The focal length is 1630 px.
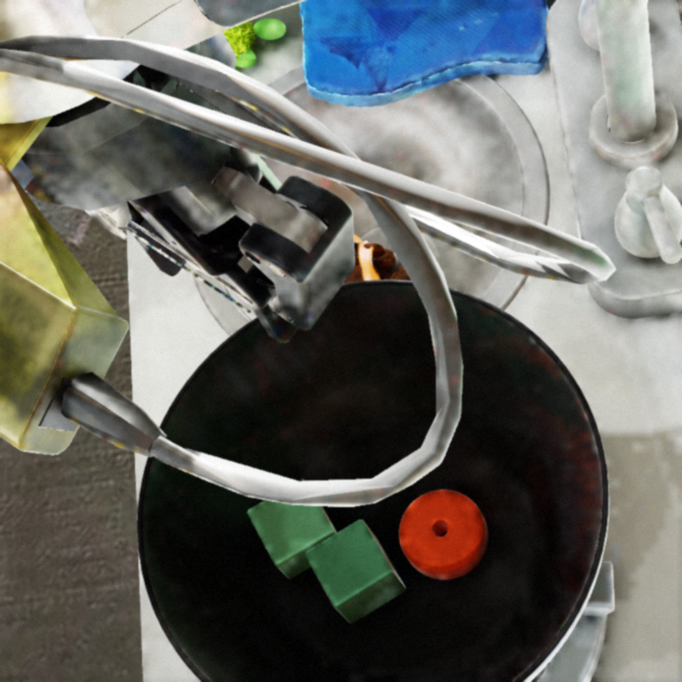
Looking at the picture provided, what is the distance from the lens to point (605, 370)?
0.67 m

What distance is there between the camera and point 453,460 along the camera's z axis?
638 millimetres

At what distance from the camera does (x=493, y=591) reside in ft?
2.02

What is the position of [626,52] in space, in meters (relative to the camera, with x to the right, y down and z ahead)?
(0.108, -0.109, 0.620)

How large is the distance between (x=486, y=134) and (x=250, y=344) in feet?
0.63

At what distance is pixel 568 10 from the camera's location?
2.374 ft

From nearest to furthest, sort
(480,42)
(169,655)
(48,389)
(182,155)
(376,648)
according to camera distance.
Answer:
(48,389) → (182,155) → (376,648) → (169,655) → (480,42)

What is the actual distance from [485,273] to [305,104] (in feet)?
0.38

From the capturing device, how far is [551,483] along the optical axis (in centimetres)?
61.7

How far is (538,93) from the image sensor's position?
72.9 cm

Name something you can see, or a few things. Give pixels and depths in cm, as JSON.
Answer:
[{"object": "green cube", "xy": [346, 572], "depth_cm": 60.4}, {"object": "red wheel", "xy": [437, 520], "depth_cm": 61.4}]

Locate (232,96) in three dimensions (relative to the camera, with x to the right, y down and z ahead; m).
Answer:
(-0.020, -0.046, 0.305)

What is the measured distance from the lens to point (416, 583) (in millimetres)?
623

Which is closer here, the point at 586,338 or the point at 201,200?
the point at 201,200

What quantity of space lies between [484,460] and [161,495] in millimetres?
126

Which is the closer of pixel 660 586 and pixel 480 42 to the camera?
pixel 660 586

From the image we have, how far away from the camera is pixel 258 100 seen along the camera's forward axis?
301mm

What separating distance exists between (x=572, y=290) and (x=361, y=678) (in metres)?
0.19
